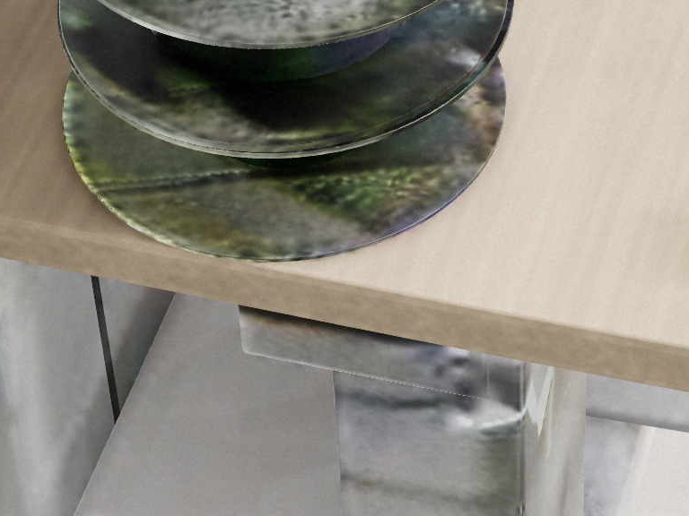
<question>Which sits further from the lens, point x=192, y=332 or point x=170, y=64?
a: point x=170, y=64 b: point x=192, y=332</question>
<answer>b: point x=192, y=332</answer>
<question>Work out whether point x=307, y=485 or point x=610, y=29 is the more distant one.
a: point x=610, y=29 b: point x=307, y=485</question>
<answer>b: point x=307, y=485</answer>
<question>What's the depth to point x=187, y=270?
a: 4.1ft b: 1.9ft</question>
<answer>a: 4.1ft</answer>
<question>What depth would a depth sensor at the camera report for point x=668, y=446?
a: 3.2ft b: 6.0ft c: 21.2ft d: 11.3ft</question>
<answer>b: 6.0ft</answer>
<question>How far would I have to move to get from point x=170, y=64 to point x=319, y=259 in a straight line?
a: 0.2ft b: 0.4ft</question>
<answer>b: 0.4ft</answer>
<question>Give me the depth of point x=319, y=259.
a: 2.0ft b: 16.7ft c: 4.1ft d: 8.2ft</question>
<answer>c: 4.1ft</answer>
